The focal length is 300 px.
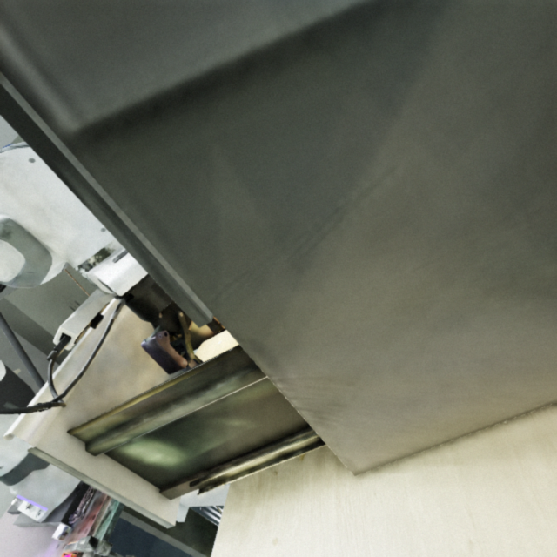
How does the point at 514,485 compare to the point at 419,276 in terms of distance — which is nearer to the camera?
the point at 419,276

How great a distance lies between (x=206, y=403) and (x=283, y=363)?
0.444 ft

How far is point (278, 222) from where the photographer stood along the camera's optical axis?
0.816 ft

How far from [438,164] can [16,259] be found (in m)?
0.429

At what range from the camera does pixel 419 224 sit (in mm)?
257

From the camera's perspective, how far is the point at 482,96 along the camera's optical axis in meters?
0.212

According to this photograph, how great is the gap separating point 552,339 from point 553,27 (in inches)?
11.72

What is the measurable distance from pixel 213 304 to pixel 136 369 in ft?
1.282

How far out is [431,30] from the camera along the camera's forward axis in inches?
7.57

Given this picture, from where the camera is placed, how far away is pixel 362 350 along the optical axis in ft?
1.060

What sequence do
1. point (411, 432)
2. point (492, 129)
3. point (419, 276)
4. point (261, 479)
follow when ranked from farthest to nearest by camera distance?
point (261, 479), point (411, 432), point (419, 276), point (492, 129)

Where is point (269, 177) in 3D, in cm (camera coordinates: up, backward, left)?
(7.8, -23.1, 0.7)

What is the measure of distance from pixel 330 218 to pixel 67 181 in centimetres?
20.6

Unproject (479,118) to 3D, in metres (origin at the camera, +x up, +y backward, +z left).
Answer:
(0.118, -0.219, -0.148)

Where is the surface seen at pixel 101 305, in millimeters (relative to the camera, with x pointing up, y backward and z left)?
(-36, -388, 231)

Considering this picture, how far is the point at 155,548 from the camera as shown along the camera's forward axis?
101.9cm

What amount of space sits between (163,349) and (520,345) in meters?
0.414

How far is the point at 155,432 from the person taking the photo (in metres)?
0.426

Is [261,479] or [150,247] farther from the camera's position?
[261,479]

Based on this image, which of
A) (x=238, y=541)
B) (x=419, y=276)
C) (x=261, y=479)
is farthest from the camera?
(x=261, y=479)

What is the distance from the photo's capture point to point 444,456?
40.7 centimetres

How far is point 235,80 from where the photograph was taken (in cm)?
19.9

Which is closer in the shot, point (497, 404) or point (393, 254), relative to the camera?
point (393, 254)
